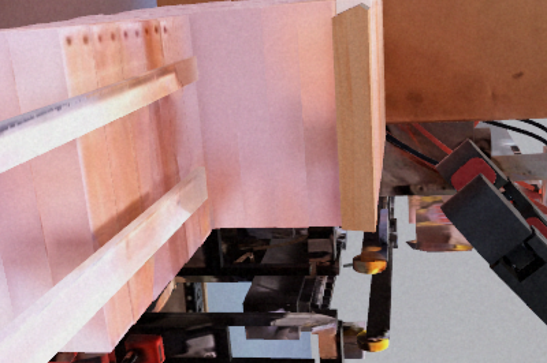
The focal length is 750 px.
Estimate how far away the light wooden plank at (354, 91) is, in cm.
60.8
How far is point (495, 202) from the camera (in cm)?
54.2
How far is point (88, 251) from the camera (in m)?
0.41
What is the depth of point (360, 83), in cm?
59.2
